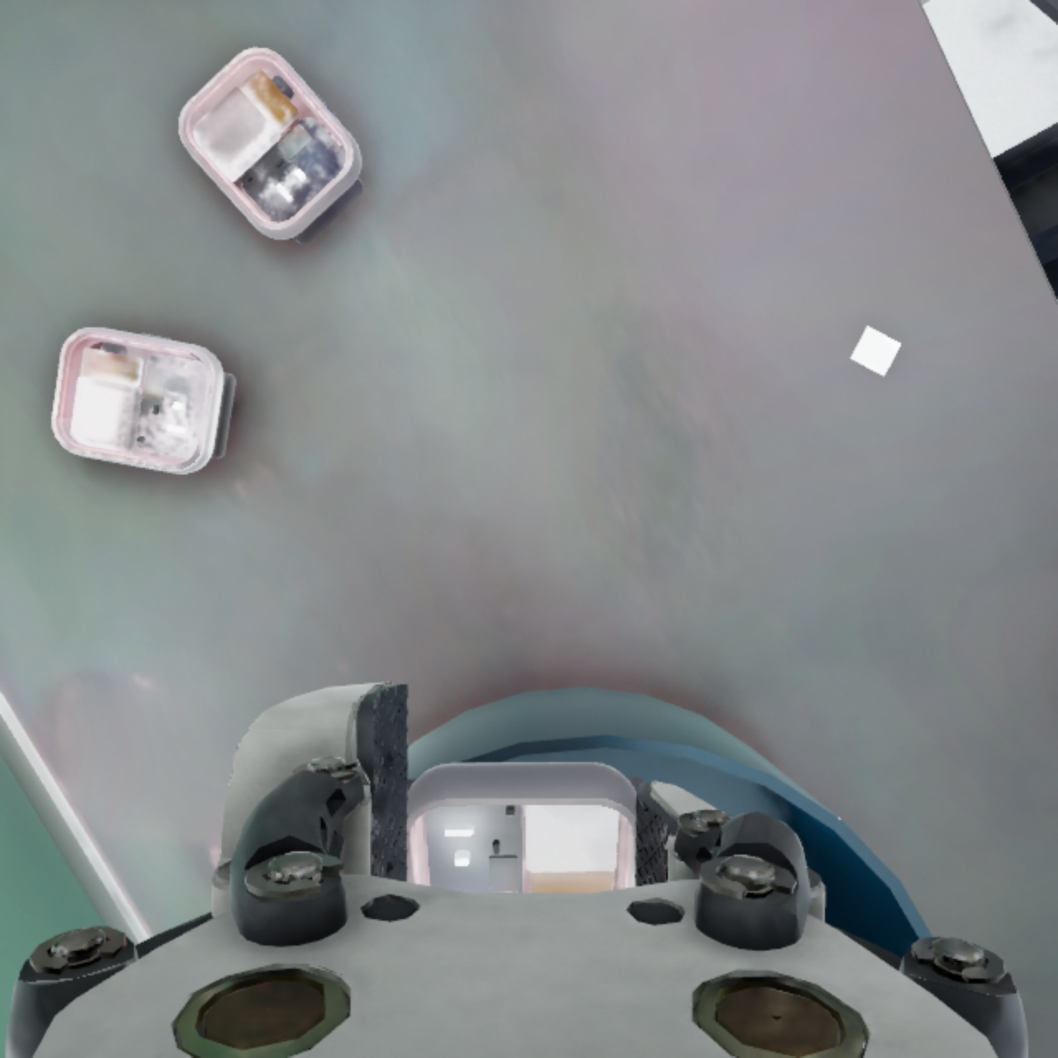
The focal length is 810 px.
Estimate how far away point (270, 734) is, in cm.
11.8
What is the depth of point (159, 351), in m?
0.242
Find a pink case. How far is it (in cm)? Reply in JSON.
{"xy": [250, 147], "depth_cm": 23.5}
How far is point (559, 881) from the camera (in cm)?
16.2
